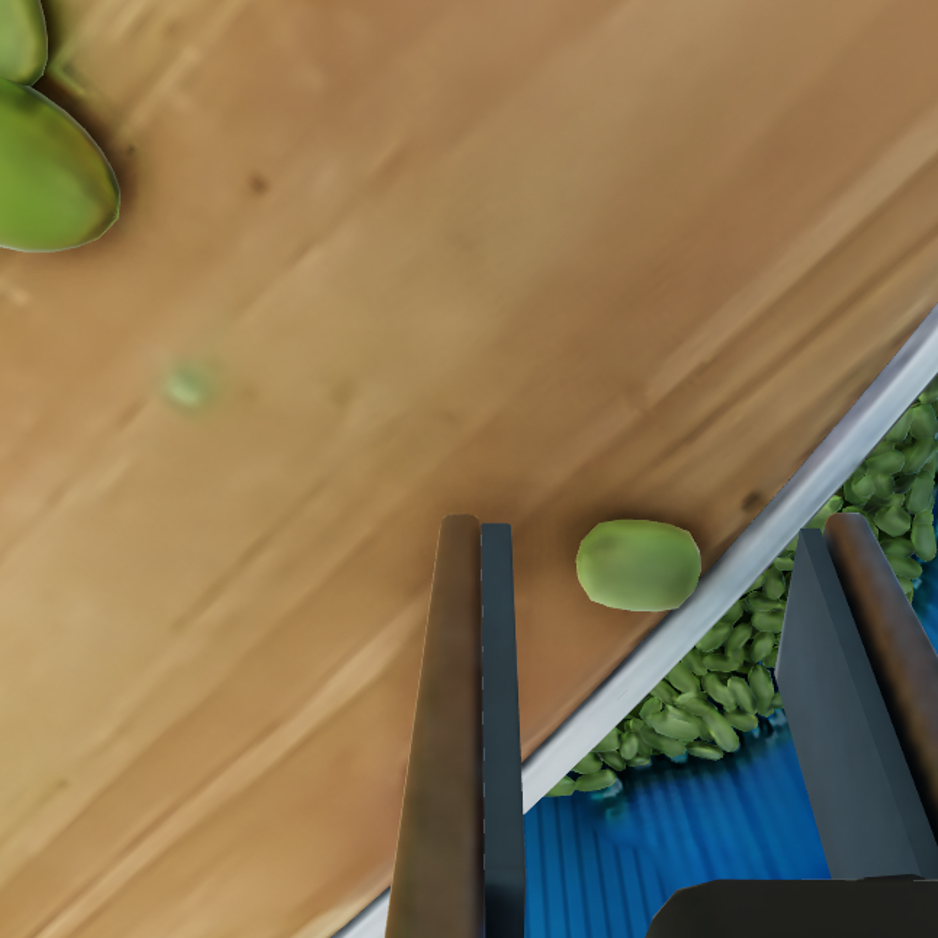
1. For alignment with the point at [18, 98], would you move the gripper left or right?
Left
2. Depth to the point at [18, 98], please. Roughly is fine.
About 5in
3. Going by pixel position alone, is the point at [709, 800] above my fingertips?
No
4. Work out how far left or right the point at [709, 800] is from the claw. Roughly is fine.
Right: 3in
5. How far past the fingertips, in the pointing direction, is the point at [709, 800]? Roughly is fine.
About 9in
